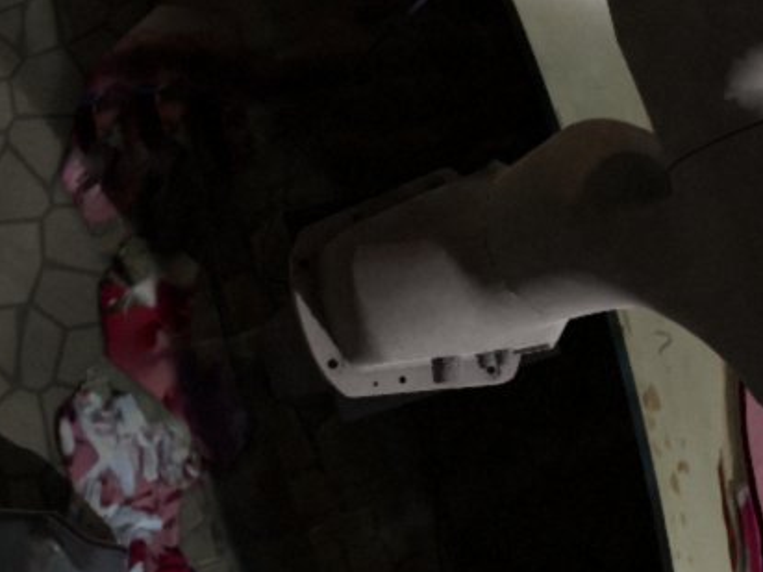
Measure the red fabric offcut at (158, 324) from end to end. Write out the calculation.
Physical span ≈ 46.0 cm
Opposite edges: (134, 237), (193, 449)
Span in pixels = √((193 - 134)² + (449 - 237)²) = 220 px
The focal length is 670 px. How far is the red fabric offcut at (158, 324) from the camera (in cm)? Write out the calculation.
Distance from the camera = focal length × physical span / span in pixels = 670 × 46.0 / 220 = 140.1 cm
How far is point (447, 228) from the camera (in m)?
0.438
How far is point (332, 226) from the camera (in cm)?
51.9
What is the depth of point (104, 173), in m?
1.307
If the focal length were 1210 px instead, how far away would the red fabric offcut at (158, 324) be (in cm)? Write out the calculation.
Distance from the camera = focal length × physical span / span in pixels = 1210 × 46.0 / 220 = 253.0 cm
